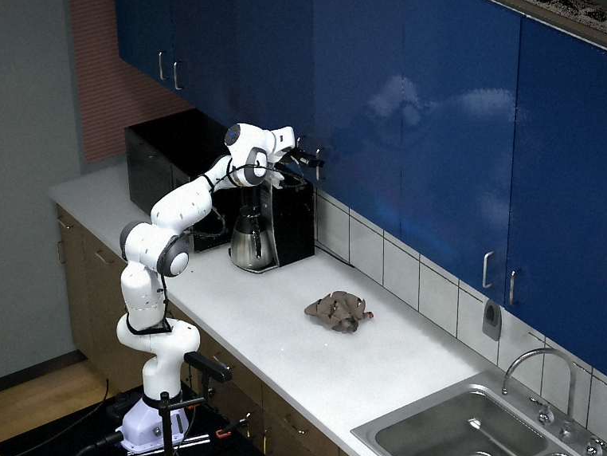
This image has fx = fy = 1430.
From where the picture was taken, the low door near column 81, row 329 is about 600 cm away.
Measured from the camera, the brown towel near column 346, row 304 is 481 cm away.
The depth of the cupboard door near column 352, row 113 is 420 cm.
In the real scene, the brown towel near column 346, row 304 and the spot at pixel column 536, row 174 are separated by 136 cm, point to point.
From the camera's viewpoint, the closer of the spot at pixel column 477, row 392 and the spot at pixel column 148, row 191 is the spot at pixel column 477, row 392.
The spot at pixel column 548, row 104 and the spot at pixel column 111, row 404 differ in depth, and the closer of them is the spot at pixel column 548, row 104.
